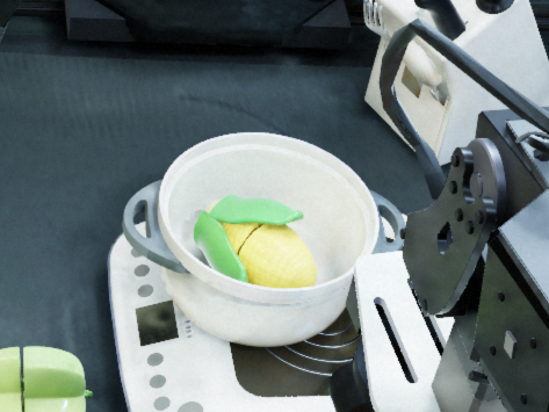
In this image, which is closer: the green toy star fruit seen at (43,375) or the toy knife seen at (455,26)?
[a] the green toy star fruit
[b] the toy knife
a
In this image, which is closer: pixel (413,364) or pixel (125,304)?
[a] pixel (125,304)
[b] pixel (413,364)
b
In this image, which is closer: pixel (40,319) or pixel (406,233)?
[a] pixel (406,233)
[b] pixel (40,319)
a
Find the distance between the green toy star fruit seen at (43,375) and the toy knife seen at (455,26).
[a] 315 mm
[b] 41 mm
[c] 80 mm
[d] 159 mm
a
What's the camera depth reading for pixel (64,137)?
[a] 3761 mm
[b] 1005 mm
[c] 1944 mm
b
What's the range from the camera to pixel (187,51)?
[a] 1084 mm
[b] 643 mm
a
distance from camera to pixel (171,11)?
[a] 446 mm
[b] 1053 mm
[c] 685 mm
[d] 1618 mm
b
